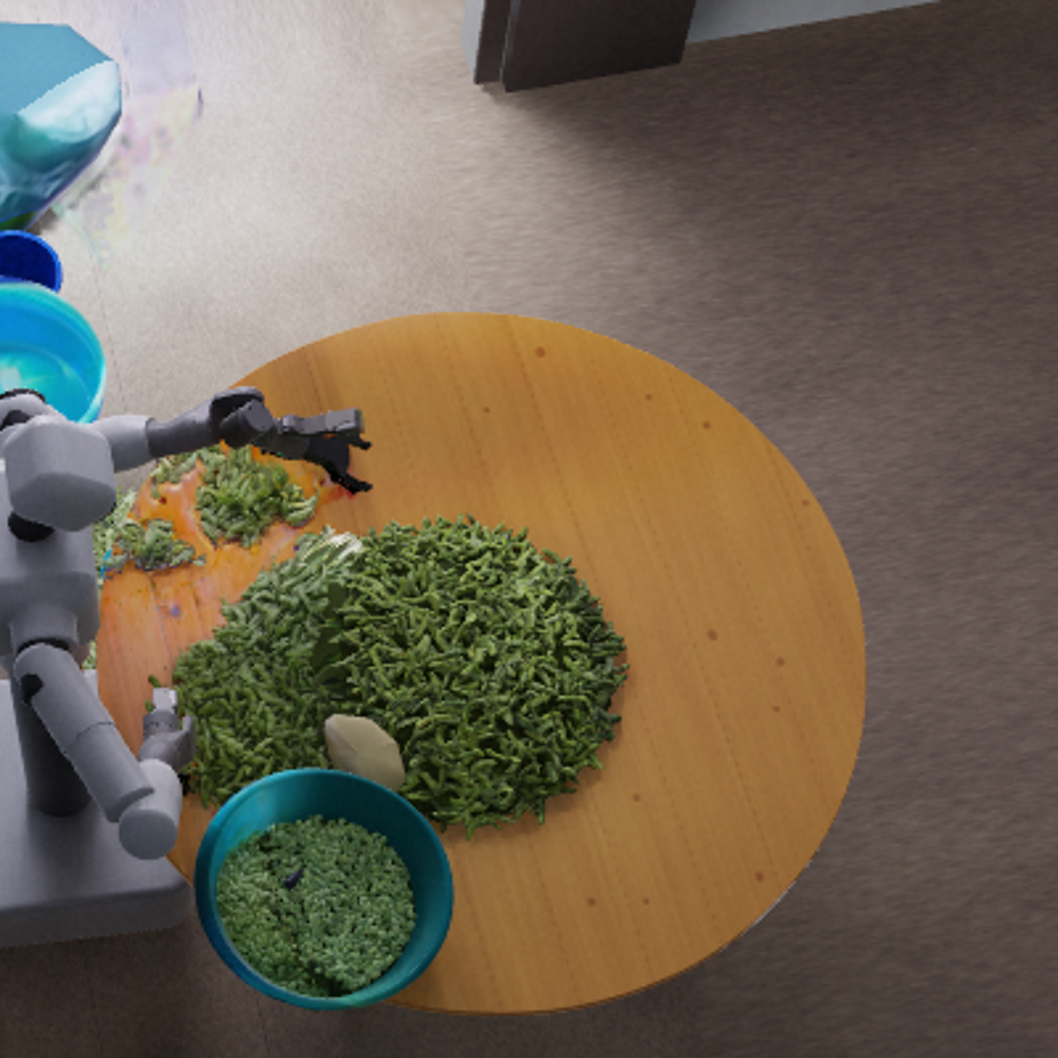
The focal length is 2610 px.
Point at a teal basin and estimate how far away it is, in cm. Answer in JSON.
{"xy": [350, 887], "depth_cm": 426.2}
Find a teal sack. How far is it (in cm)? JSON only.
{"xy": [43, 109], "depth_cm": 578.7}
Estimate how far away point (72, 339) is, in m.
5.490
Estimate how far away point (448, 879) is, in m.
4.182
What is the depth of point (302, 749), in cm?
439.7
